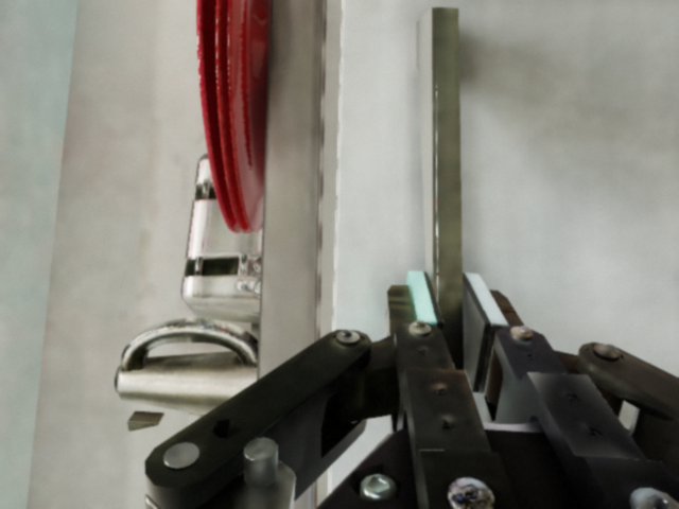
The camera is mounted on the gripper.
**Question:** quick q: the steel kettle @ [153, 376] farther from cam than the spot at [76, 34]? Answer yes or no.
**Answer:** No.

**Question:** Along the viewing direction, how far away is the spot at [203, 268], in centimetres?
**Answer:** It's roughly 76.9 centimetres from the lens.

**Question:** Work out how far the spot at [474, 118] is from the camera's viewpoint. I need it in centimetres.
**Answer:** Maybe 19.5 centimetres.

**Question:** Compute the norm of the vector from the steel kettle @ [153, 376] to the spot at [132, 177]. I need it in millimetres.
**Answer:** It's about 477 millimetres.

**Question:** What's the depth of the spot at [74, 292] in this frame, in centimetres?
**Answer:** The spot at [74, 292] sits about 99.8 centimetres away.

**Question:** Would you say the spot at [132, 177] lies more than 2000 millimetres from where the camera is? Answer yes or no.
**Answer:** No.

